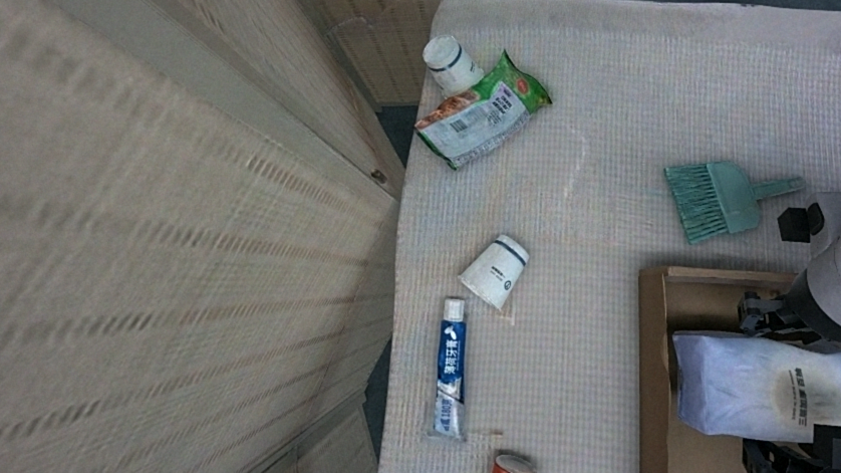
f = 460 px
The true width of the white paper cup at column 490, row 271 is 2.4 inches.
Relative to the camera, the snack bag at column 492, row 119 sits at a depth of 27.1 inches.
